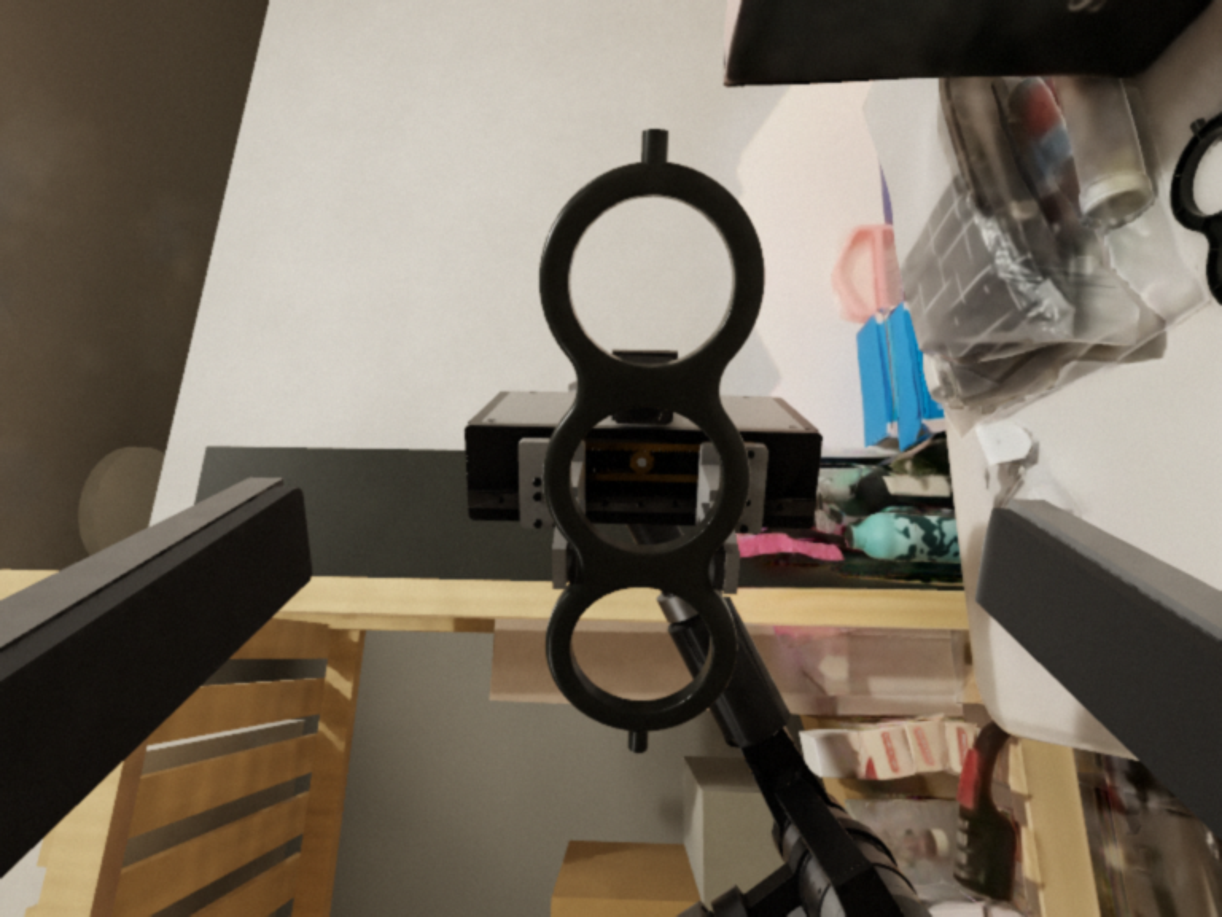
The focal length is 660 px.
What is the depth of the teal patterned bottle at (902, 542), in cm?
88.9
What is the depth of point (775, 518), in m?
0.289
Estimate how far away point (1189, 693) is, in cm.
5.0
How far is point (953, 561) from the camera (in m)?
0.881
